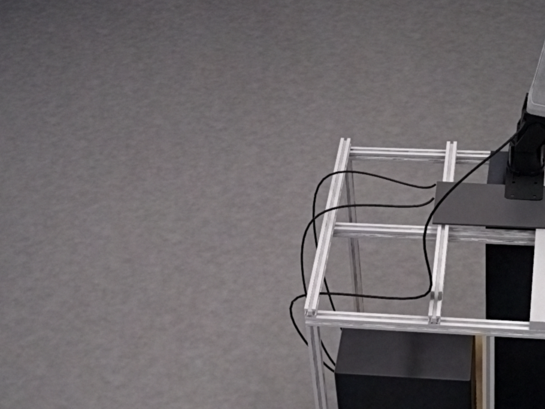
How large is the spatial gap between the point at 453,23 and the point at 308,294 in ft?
7.238

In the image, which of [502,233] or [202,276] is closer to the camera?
[502,233]

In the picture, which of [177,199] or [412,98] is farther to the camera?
[412,98]

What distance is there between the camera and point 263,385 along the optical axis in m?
3.019

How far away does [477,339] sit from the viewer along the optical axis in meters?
2.821

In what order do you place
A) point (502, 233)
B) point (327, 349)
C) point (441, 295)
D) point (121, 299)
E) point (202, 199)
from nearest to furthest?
point (441, 295) → point (502, 233) → point (327, 349) → point (121, 299) → point (202, 199)

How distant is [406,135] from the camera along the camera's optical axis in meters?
3.753

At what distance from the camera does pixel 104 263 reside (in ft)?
11.274

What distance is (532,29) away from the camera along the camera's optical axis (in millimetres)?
4137

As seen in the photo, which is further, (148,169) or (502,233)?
(148,169)

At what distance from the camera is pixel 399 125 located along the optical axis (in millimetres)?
3795

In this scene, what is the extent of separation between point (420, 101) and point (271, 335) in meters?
1.066

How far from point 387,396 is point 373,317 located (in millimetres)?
247

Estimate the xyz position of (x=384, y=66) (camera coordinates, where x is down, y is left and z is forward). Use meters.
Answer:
(-0.433, -0.351, 4.056)

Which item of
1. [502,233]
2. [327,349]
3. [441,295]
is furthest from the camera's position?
[327,349]

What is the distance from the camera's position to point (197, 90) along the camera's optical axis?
4.062 meters

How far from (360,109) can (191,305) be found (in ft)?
3.095

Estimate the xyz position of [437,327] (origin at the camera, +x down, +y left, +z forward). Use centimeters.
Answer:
(20.6, -27.7, 216.4)

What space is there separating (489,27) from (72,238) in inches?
61.23

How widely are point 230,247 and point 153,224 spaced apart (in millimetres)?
252

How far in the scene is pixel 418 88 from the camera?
393.7cm

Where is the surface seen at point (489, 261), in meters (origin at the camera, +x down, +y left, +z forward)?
(0.112, -0.422, 2.509)

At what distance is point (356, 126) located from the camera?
3816 mm
